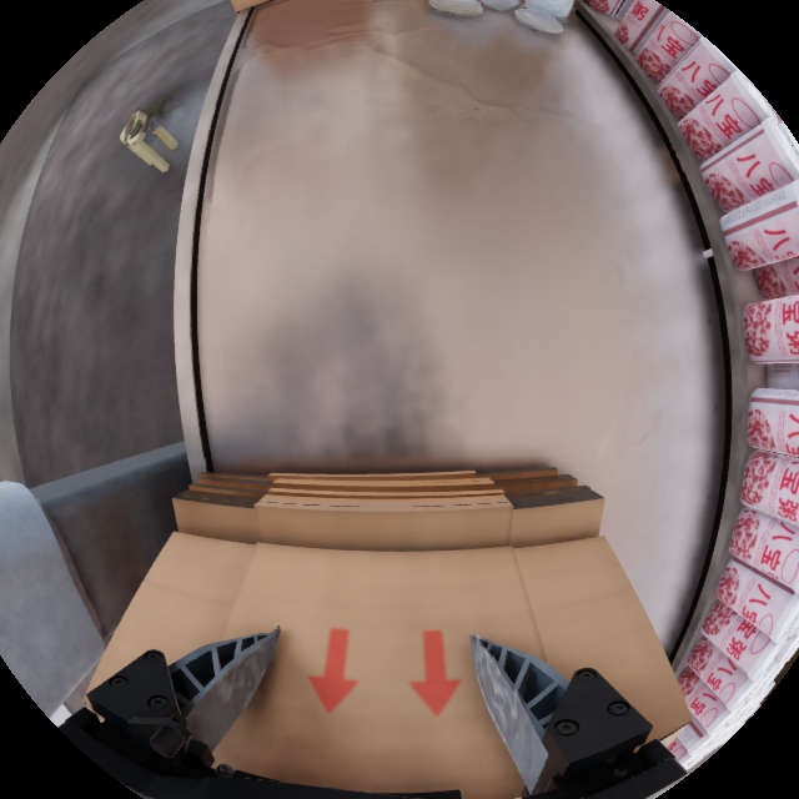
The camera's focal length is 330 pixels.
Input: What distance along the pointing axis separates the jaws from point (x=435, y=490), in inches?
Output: 2.9 in.
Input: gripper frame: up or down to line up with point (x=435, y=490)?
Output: Up.
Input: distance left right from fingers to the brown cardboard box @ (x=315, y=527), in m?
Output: Left by 0.034 m.
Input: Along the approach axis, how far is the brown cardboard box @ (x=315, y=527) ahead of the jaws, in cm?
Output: 4.2 cm.
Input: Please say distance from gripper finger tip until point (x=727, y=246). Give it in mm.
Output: 429 mm.
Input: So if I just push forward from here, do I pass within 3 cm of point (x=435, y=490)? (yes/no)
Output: No.
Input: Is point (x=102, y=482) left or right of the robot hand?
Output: Left.
